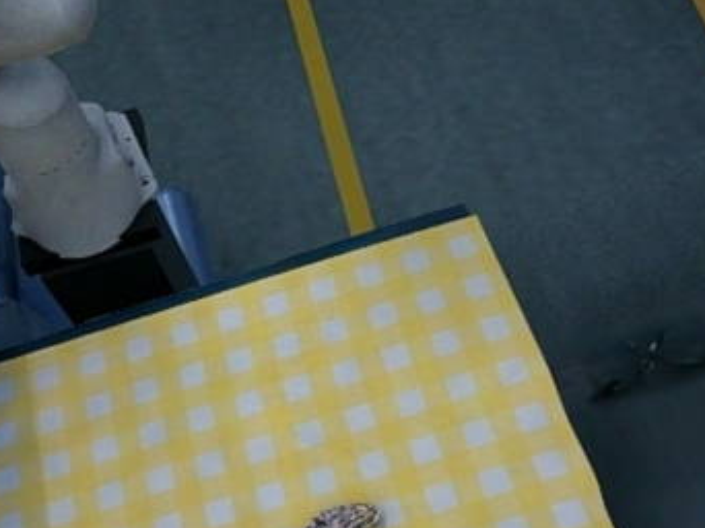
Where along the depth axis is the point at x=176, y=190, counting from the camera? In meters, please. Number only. 1.99
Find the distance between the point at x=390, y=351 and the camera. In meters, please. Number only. 1.22
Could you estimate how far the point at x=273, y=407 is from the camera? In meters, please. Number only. 1.21
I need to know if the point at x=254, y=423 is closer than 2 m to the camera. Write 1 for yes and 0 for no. 1
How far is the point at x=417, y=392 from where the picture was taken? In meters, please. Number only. 1.19
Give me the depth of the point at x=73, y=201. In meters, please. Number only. 1.28
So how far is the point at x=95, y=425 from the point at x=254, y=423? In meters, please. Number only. 0.18
